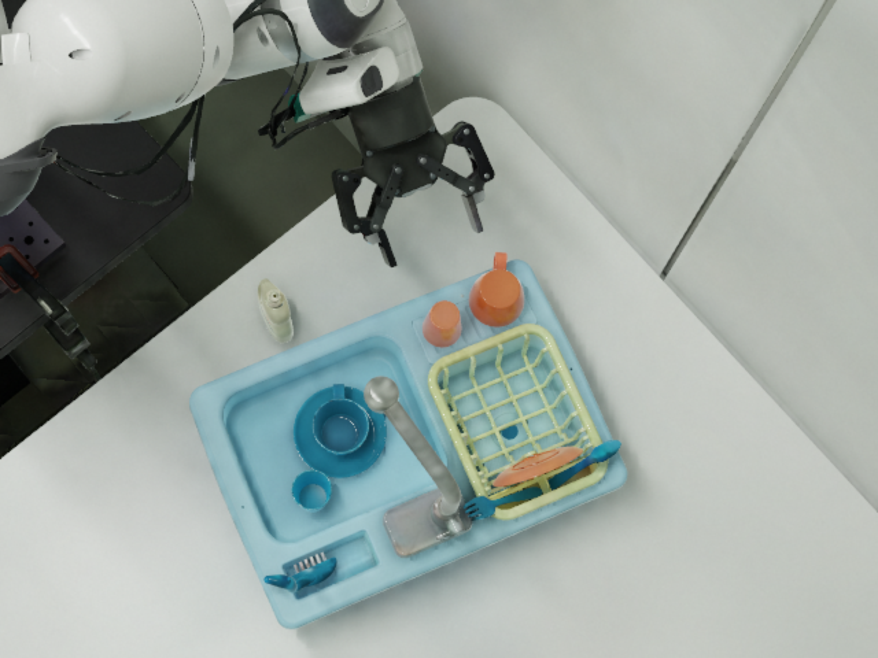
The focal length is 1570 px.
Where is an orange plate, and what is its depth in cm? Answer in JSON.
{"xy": [548, 464], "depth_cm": 156.5}
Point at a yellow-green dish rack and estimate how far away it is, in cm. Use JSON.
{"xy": [513, 513], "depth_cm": 159.1}
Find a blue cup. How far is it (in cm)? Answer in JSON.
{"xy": [342, 436], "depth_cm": 166.3}
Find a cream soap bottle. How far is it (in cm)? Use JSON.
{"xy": [277, 325], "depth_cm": 168.2}
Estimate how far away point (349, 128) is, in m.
2.45
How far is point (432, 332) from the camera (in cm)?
160.7
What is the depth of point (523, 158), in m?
1.81
